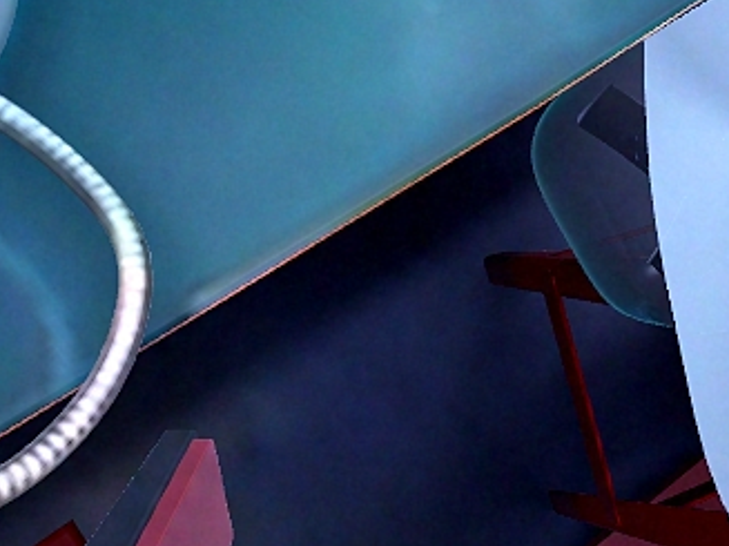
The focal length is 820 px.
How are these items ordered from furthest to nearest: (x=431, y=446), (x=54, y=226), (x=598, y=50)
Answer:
1. (x=431, y=446)
2. (x=598, y=50)
3. (x=54, y=226)

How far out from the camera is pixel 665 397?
1.02 m

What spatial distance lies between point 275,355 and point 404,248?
0.19 m

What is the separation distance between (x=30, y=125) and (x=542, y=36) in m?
0.13

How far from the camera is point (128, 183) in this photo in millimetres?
201

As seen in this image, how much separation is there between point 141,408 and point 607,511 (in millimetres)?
511

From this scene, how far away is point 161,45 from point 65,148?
48mm

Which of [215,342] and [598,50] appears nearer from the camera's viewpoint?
[598,50]

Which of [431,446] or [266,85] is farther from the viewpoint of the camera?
[431,446]

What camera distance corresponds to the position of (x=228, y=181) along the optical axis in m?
0.20

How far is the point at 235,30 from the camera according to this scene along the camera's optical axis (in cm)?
20.6

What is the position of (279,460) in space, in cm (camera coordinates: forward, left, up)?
(93.6, 9.2, -21.0)

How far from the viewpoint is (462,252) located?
98.2 centimetres

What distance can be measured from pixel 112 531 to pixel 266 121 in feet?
0.38

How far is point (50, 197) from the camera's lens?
198mm

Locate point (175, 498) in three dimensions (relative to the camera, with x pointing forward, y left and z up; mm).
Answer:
(120, 26, -32)

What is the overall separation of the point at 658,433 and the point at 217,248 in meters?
0.94

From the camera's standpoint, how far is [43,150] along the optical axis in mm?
165

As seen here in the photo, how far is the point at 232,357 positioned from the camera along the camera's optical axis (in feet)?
3.06

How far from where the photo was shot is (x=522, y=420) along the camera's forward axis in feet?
3.24

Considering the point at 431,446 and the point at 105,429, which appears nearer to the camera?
the point at 105,429

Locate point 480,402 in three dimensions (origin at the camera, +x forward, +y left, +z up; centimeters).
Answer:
(97.9, -14.1, -15.7)

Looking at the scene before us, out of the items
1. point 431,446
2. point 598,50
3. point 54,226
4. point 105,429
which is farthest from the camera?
point 431,446
